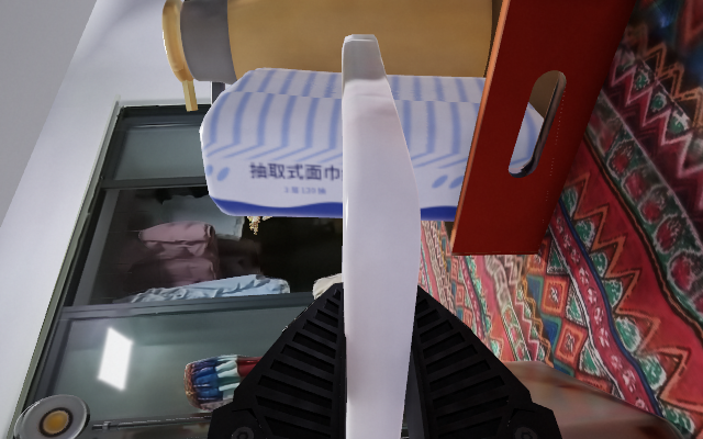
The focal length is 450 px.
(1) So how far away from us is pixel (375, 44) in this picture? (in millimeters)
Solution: About 198 mm from the camera.
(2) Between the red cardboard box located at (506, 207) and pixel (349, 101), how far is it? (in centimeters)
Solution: About 19.7 cm apart.
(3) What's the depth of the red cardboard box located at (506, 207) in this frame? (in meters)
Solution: Somewhere near 0.304 m.
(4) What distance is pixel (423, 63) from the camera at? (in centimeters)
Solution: 40.6 cm from the camera.
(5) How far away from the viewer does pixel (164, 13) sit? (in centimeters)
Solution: Somewhere near 40.2 cm.
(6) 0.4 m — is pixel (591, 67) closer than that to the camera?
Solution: Yes
